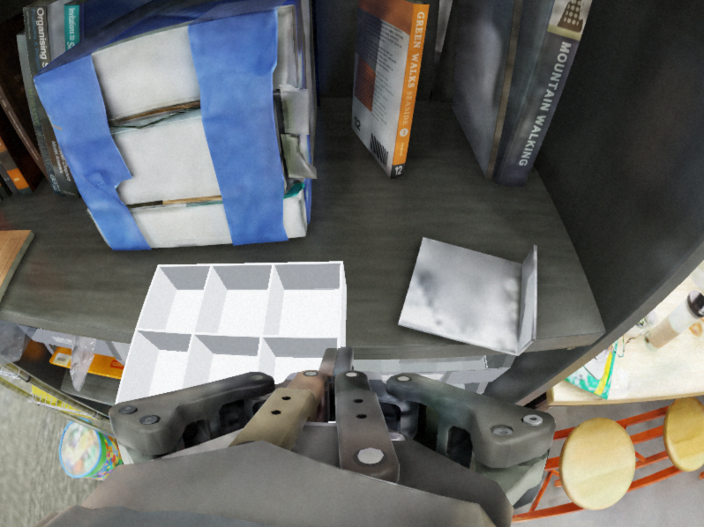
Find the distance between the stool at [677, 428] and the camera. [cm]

83.0cm

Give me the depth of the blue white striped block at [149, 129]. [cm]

20.3cm

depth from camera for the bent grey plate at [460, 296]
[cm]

25.5cm

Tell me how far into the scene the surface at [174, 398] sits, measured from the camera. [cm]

9.2cm

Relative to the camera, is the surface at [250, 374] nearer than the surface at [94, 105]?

yes

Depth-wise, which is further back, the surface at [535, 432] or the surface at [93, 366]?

the surface at [93, 366]

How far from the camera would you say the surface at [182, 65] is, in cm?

18.0cm

